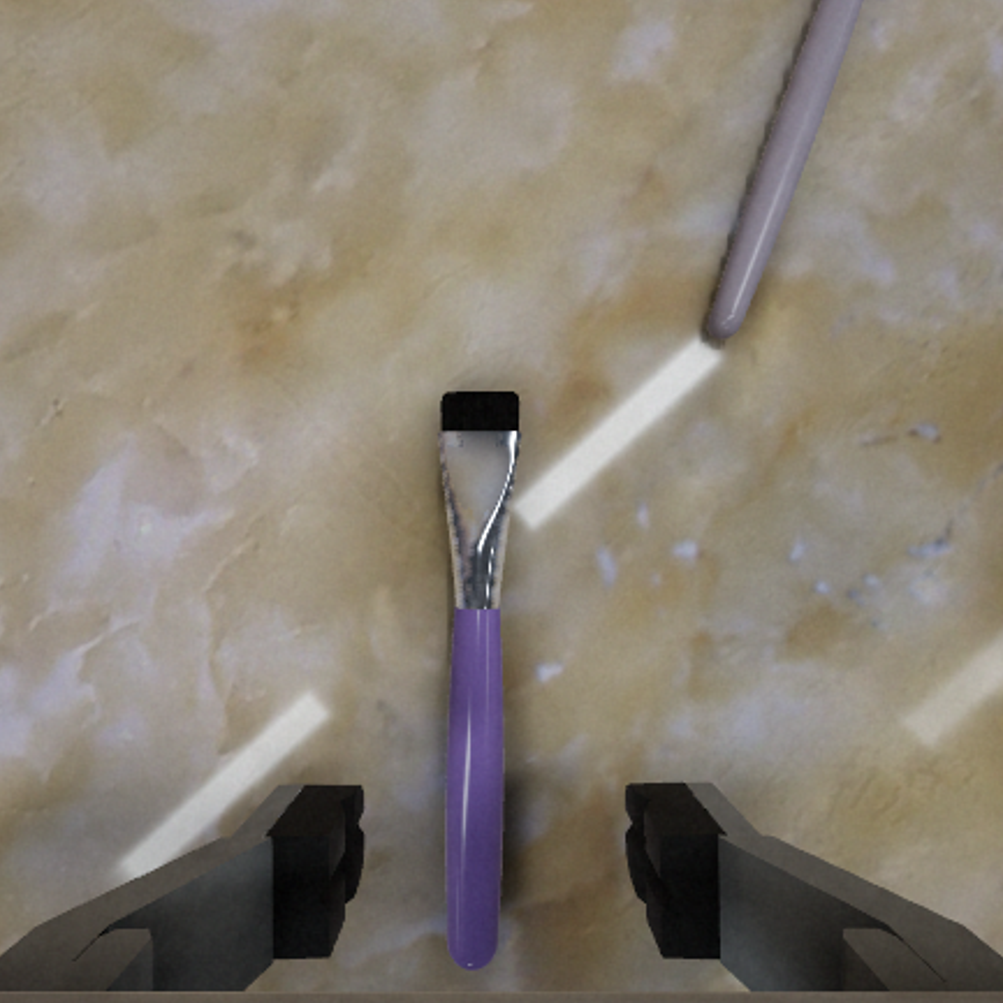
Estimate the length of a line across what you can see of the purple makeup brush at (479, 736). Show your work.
True size ≈ 13.8 cm
Opposite edges: (479, 392), (479, 967)
Apparent size = 967 - 392 = 575 px
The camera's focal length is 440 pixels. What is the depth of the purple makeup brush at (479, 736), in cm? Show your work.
Depth = focal length × true size / apparent size = 440 × 13.8 / 575 = 10.6 cm
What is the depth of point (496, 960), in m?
0.118
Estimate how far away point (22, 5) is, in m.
0.122
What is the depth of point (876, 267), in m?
0.118
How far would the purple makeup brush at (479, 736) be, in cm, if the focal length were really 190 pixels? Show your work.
Depth = focal length × true size / apparent size = 190 × 13.8 / 575 = 4.6 cm
